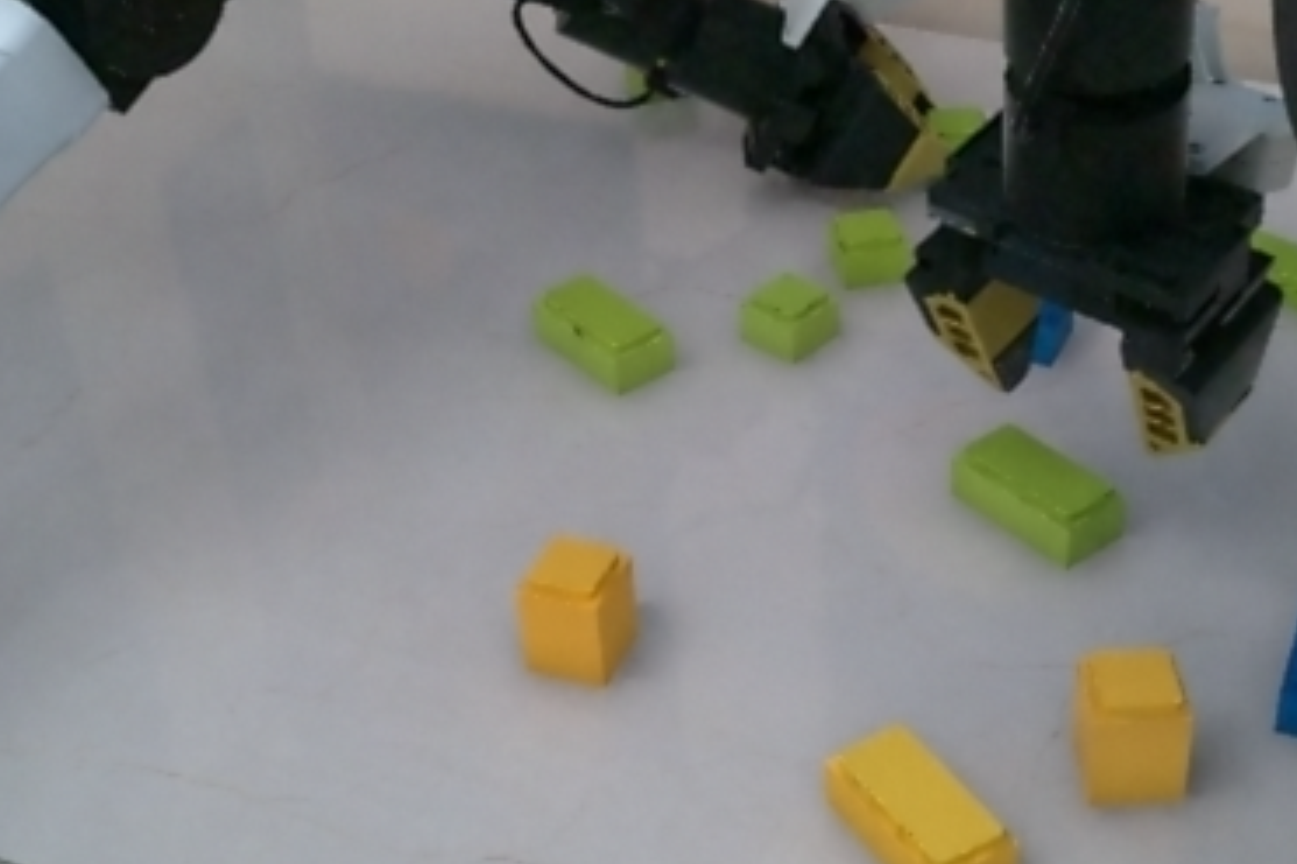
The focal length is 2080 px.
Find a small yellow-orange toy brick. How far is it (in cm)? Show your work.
Position in the image: (1116, 757)
Edges: (1128, 650), (1136, 803)
Size in pixels = sqrt((1136 - 1128)^2 + (803 - 650)^2) = 153 px
Actual size ≈ 5.1 cm
Distance from the camera = focal length * actual size / size in pixels = 2080 * 5.1 / 153 = 69.3 cm
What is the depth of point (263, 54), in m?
1.21
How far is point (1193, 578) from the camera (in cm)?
78.4
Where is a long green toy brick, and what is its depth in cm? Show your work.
Position in the image: (1078, 505)
Edges: (965, 447), (1111, 542)
Size in pixels = sqrt((1111 - 965)^2 + (542 - 447)^2) = 174 px
Actual size ≈ 6.8 cm
Distance from the camera = focal length * actual size / size in pixels = 2080 * 6.8 / 174 = 81.3 cm
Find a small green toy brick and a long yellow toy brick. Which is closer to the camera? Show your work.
Small green toy brick: pixel (784, 313), depth ≈ 90.6 cm
Long yellow toy brick: pixel (872, 774), depth ≈ 67.7 cm
Comparison: 67.7 < 90.6
Answer: long yellow toy brick
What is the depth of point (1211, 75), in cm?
72.0
